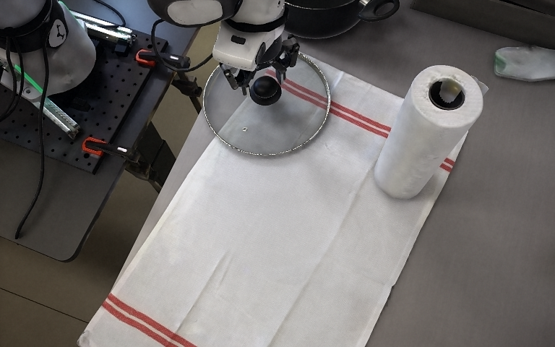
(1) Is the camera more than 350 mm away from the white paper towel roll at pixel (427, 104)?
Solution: yep
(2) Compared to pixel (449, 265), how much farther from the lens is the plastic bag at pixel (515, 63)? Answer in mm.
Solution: How much farther the plastic bag at pixel (515, 63) is than pixel (449, 265) from the camera: 139 mm.
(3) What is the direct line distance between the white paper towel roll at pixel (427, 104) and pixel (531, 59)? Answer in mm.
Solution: Measured point to point, the white paper towel roll at pixel (427, 104) and pixel (531, 59) are 493 mm apart.
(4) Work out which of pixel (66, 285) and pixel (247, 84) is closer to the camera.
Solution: Of pixel (66, 285) and pixel (247, 84), the camera is closer to pixel (247, 84).
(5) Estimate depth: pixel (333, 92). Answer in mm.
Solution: From the look of it, pixel (333, 92) is 908 mm from the camera.
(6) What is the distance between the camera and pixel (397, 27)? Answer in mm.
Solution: In camera coordinates, pixel (397, 27) has a depth of 970 mm.
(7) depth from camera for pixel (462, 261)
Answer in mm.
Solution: Measured from the camera, pixel (462, 261) is 781 mm away.
